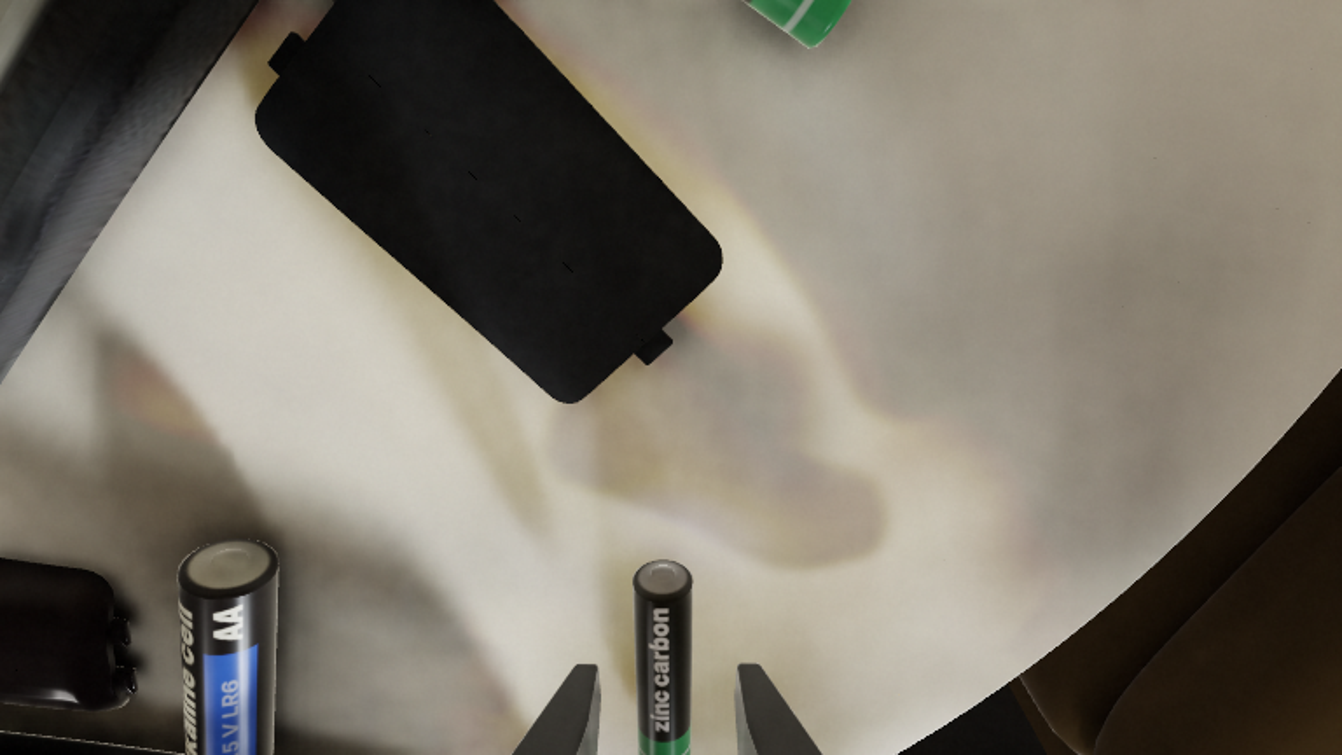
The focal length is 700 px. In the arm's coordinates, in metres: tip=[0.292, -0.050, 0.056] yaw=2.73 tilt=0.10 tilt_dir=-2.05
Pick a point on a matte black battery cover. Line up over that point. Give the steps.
Matte black battery cover: at (608, 243)
Going straight down, the gripper lands at: (667, 639)
Error right in the picture: about -0.008 m
Error up in the picture: about 0.075 m
Picture right, in the arm's axes = (cos(yaw), sin(yaw)) = (cos(2.73), sin(2.73)) = (-0.916, 0.400)
Picture up, in the arm's axes = (-sin(yaw), cos(yaw)) = (-0.400, -0.916)
Move = error right * picture right + error up * picture up = -0.008 * (-0.916, 0.400) + 0.075 * (-0.400, -0.916) = (-0.023, -0.072) m
Goal = tip + move = (0.292, -0.050) + (-0.023, -0.072) = (0.269, -0.122) m
Length of the move = sqrt((-0.023)^2 + (-0.072)^2) = 0.076 m
Already lined up (within 0.02 m)? 0.076 >= 0.02, so no
